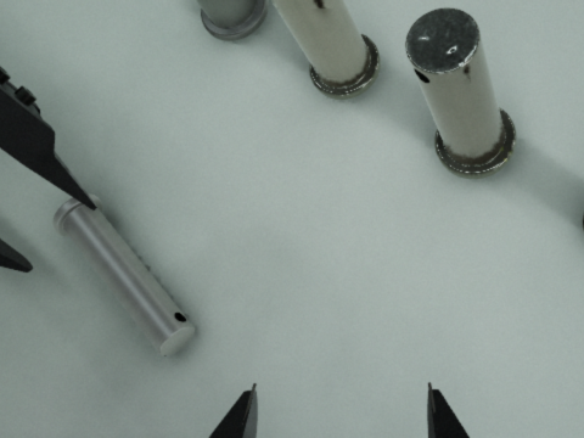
Compute the depth of the thin pin at 128,273 in camera coordinates.
11.1 inches
Would you mind estimating how wide the silver metal pin at 464,68 is?
0.7 inches
How far apart, point to point, are the silver metal pin at 464,68 and the thin pin at 128,273?
5.2 inches
So how far away from us is the silver metal pin at 464,68 in this picture?
8.6 inches
